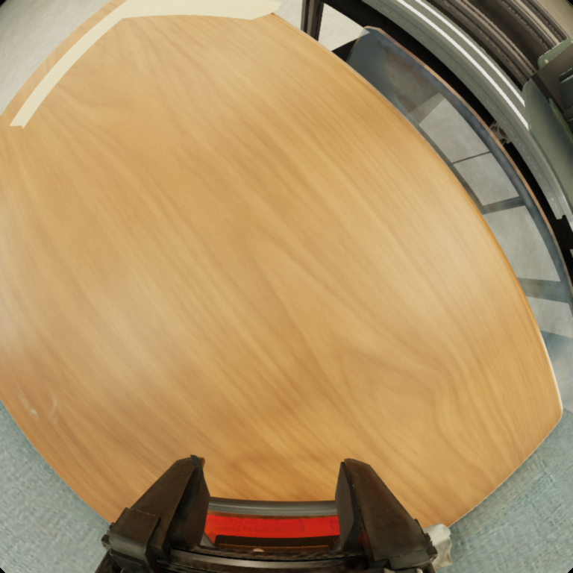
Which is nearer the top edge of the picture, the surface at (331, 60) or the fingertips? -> the surface at (331, 60)
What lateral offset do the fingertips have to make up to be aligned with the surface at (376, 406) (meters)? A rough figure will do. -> right 0.06m
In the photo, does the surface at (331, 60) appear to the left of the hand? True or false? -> false
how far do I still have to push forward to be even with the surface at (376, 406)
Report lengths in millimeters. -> 55mm
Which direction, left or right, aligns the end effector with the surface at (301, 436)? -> right
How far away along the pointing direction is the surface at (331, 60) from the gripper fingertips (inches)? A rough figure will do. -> 2in
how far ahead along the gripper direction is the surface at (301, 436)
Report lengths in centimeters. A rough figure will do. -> 6cm
